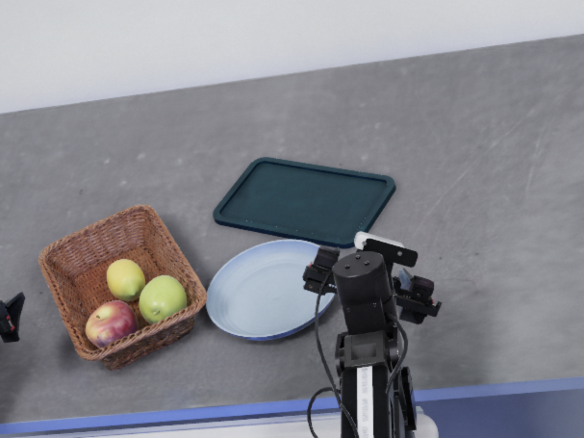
the red peach near 120,322 further than 1 meter from cam yes
quick q: pixel 217,51 farther from cam than the green fruit near 169,291? yes
how far away is pixel 64,391 from the camera in this shot The distance between the lens and pixel 64,391 is 1.70 meters.
So is the dark tray near 306,190 further from the camera than 1 meter, would you say? yes
Hey, which is nearer the camera, the yellow lemon near 130,274 or pixel 313,18? Depth-wise, of the yellow lemon near 130,274 and pixel 313,18, the nearer is the yellow lemon near 130,274.
Estimate how far the green fruit near 169,291 lies from the dark tray near 306,190 in the physical scene. The estimated distance from the green fruit near 169,291 to the dark tray near 306,190 is 0.33 meters.
does pixel 483,356 exceed 0.7 meters in distance from the camera yes
What's the range from the camera to pixel 0,404? From the lens, pixel 0,404 is about 1.71 meters away.
